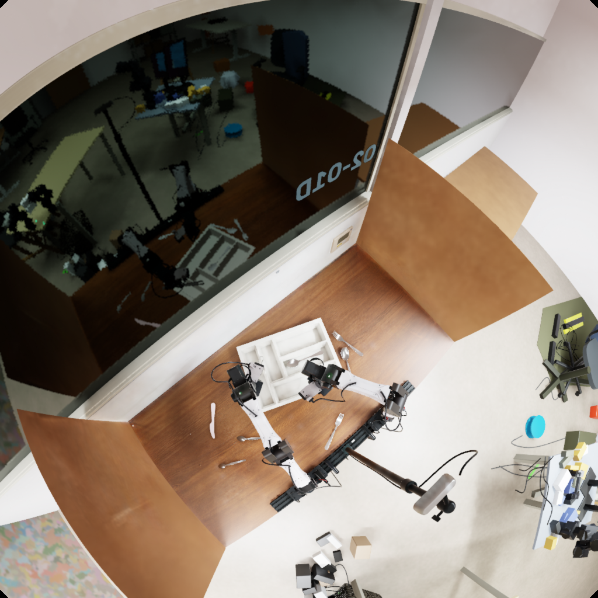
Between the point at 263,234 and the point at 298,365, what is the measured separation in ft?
2.221

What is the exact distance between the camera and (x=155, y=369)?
1.022 m

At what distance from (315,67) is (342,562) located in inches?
107.19

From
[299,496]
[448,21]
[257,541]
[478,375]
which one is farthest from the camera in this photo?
[478,375]

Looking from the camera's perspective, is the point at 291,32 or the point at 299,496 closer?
the point at 291,32

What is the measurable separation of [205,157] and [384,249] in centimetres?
110.9

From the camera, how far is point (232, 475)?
114.5cm

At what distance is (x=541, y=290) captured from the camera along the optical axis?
0.754 m

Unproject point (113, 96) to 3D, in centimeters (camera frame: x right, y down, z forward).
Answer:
(-29.1, -31.8, 30.5)

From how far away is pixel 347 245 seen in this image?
156.4 centimetres

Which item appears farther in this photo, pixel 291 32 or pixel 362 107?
pixel 362 107

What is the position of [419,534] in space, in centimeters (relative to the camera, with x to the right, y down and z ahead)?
(94.4, 184.1, 157.9)

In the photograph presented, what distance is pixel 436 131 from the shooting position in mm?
1282

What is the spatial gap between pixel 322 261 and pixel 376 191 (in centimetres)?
45.9

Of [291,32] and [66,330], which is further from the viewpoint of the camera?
[66,330]

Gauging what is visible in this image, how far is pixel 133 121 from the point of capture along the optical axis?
0.368 metres

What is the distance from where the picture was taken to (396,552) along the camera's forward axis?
152.3 centimetres

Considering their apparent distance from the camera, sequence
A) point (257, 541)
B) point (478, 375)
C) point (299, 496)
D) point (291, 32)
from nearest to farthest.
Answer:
point (291, 32) < point (299, 496) < point (257, 541) < point (478, 375)

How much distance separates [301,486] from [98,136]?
125.3 cm

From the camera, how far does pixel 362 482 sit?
1.764 m

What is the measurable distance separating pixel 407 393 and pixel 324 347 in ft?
1.797

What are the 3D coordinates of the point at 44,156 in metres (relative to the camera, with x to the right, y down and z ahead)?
(-0.401, -0.224, 0.286)

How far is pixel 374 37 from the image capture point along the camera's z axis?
519 millimetres
